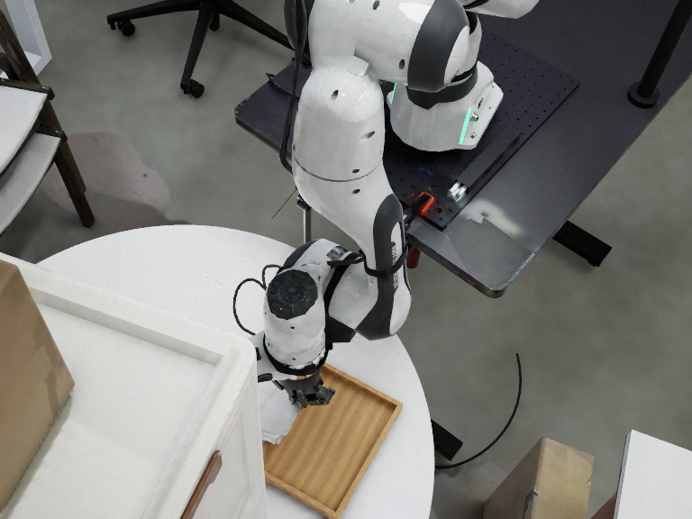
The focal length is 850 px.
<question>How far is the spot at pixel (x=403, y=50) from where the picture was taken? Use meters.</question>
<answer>The range from the camera to the spot at pixel (x=403, y=50) is 0.92 m.</answer>
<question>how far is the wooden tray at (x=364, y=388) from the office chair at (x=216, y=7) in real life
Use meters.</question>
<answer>The distance from the office chair at (x=216, y=7) to the wooden tray at (x=364, y=388) is 1.88 m.</answer>
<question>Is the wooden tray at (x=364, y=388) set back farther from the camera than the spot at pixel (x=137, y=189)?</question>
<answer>No.</answer>
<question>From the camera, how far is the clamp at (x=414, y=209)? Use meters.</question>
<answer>From where the picture was taken, the clamp at (x=414, y=209) is about 1.40 m away.</answer>
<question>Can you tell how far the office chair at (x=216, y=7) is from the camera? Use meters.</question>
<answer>The office chair at (x=216, y=7) lies at roughly 2.93 m from the camera.</answer>
